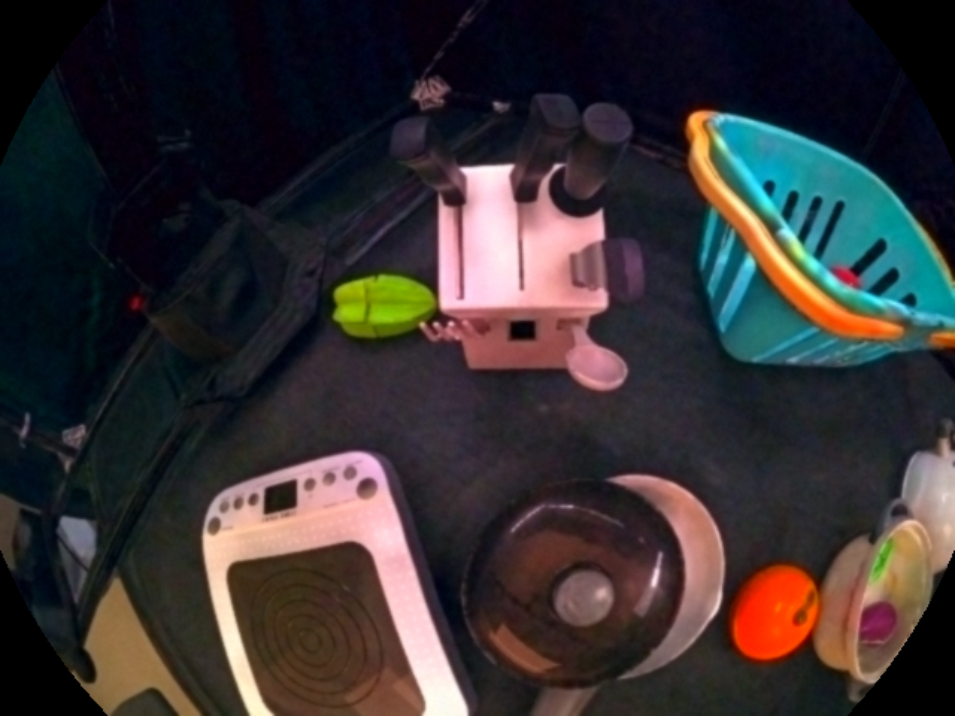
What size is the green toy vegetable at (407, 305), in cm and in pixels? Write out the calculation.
Actual span ≈ 4.8 cm
Endpoints: (370, 305), (437, 305)
Apparent span = 437 − 370 = 67 px
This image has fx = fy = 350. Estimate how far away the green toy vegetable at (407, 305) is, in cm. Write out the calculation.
Depth = focal length × actual span / apparent span = 350 × 4.8 / 67 = 25.1 cm
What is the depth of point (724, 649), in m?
0.131
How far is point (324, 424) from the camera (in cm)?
23.7
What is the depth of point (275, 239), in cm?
30.9
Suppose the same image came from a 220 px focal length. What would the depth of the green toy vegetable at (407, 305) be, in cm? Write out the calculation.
Depth = focal length × actual span / apparent span = 220 × 4.8 / 67 = 15.8 cm
